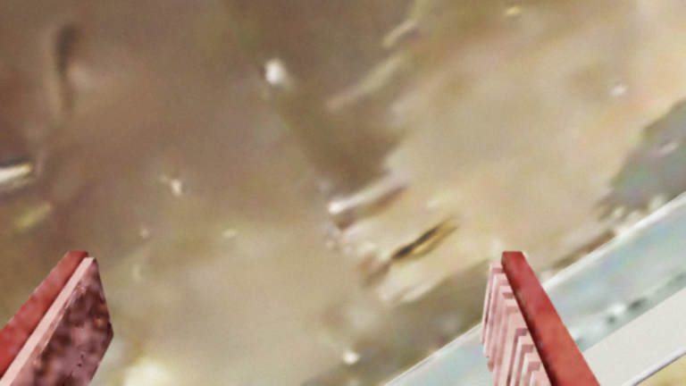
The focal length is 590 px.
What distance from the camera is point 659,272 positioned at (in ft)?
0.737

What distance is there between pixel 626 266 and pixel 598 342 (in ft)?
0.103

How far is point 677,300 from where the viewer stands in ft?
0.725

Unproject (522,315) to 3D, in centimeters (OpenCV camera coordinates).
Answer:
(3.3, 2.2, 10.7)

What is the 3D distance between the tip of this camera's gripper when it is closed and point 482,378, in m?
0.133

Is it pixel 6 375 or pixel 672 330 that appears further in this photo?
pixel 672 330

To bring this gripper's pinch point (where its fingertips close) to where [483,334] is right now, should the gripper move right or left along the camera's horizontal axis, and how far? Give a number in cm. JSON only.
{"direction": "right", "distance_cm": 4.0}

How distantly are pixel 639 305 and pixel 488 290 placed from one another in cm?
13.7

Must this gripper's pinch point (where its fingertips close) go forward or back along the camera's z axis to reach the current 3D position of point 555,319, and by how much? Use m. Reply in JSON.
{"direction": "back", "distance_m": 0.023}

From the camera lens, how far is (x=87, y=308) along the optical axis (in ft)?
0.381

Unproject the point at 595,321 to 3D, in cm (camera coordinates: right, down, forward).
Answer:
(9.7, 4.9, 22.7)

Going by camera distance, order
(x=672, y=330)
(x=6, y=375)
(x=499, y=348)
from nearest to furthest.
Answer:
(x=6, y=375), (x=499, y=348), (x=672, y=330)

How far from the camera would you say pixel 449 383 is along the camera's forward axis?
0.231 m

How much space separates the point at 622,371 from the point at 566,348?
0.131m

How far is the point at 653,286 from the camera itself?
0.739 ft

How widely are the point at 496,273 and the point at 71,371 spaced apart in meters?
0.082

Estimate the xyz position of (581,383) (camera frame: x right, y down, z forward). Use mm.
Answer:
(36, 29, 89)

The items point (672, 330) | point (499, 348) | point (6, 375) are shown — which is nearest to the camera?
point (6, 375)

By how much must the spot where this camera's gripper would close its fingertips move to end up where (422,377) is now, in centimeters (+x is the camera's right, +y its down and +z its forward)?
(4.1, 5.0, 10.6)

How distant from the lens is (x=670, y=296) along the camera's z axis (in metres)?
0.226

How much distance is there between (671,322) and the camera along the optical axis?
0.213 meters

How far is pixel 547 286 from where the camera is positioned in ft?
0.742

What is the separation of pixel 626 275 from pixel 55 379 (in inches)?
7.89

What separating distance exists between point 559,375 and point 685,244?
16.5 cm

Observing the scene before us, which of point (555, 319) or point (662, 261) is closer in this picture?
point (555, 319)

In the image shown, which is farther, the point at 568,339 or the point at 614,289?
the point at 614,289

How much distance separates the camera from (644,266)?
22.5 cm
